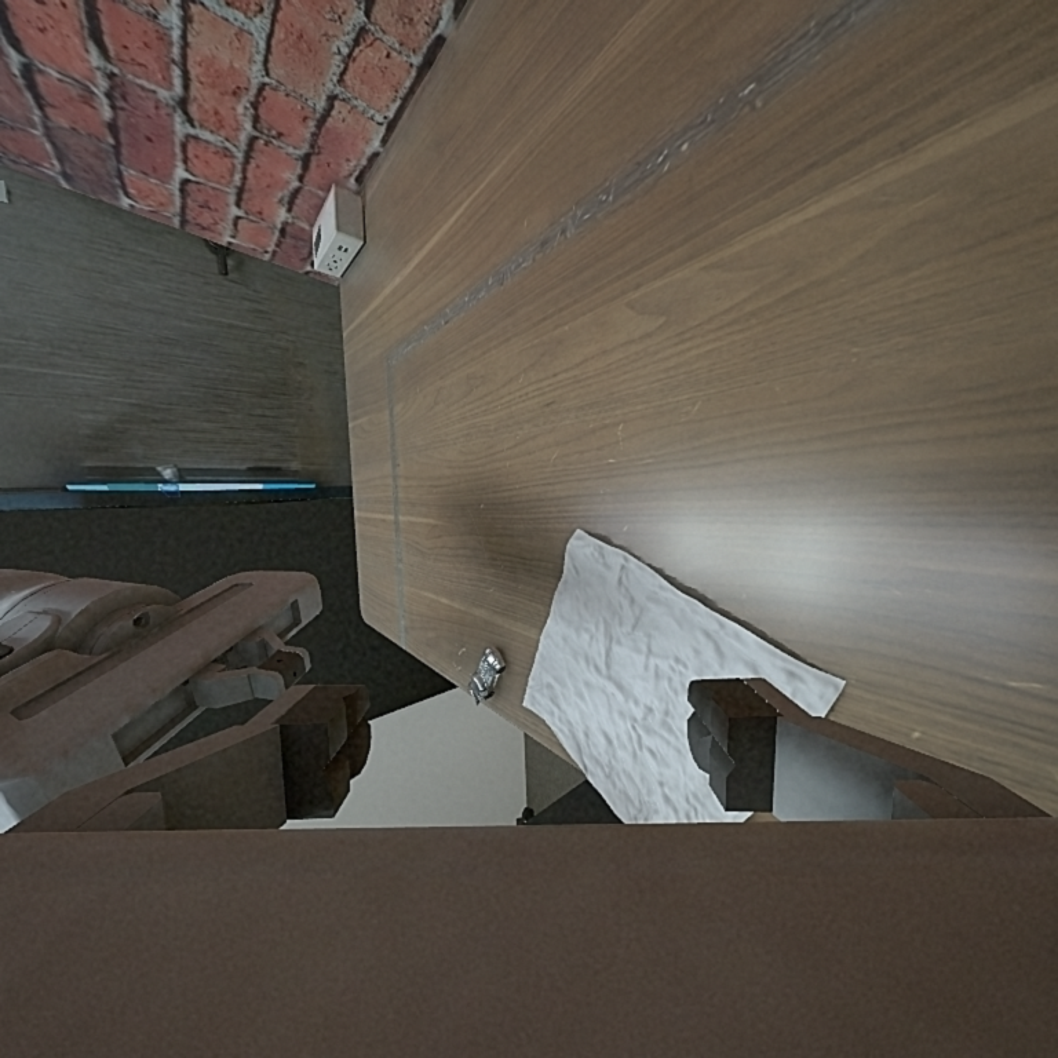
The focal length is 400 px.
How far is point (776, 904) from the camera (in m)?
0.029
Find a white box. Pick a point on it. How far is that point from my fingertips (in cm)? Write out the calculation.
Where the fingertips would meet: at (528, 710), depth ~ 8.9 cm
White box: at (346, 214), depth ~ 62.6 cm
Forward = object depth - fingertip depth = 62.6 - 8.9 = 53.7 cm
Right of the fingertips ~ -28.5 cm
Down from the fingertips ~ -53.1 cm
Distance = sqrt(forward**2 + right**2 + down**2) = sqrt(53.7**2 + (-28.5)**2 + (-53.1)**2) = 80.7 cm
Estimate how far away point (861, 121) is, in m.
0.186
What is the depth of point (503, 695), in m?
0.450
